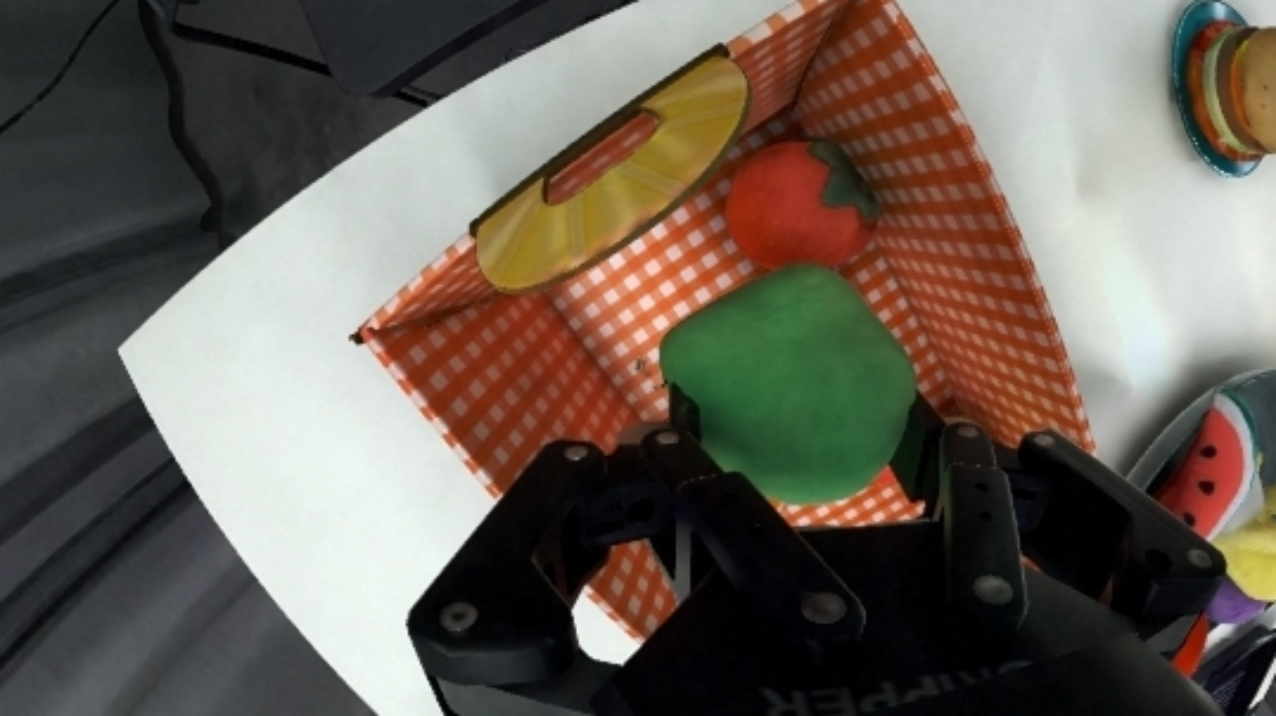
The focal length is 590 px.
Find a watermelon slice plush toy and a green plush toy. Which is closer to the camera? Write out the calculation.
Watermelon slice plush toy: at (1208, 482), depth ≈ 22.3 cm
Green plush toy: at (805, 408), depth ≈ 13.2 cm
Compare the depths: 13.2 < 22.3
Closer: green plush toy
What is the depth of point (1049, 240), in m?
0.24
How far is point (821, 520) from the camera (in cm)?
28.5
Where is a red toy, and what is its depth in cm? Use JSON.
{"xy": [790, 207], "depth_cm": 19.3}
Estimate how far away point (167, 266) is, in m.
0.81
